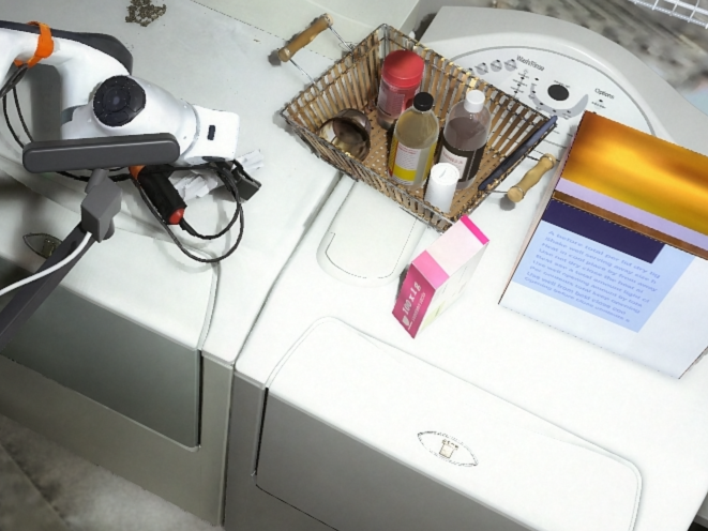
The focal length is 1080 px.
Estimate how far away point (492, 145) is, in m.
1.748
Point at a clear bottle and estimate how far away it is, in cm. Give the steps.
Pixel: (413, 131)
Edges: (393, 135), (435, 145)
Span in pixels = sqrt((435 - 393)^2 + (145 - 135)^2) = 43 px
True span: about 6.4 cm
Distance from the camera = focal length * true span / span in pixels = 1080 * 6.4 / 43 = 160.7 cm
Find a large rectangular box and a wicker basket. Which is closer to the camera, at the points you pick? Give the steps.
Large rectangular box: pixel (676, 256), depth: about 135.1 cm
Wicker basket: pixel (464, 206), depth: about 165.3 cm
Depths: 135.1 < 165.3
Answer: large rectangular box
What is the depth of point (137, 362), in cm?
182.1
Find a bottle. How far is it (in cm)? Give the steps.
Pixel: (469, 148)
Edges: (441, 140), (484, 150)
Span in pixels = sqrt((484 - 441)^2 + (150 - 140)^2) = 44 px
True span: about 6.5 cm
Distance from the camera = focal length * true span / span in pixels = 1080 * 6.5 / 44 = 159.5 cm
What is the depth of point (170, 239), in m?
1.680
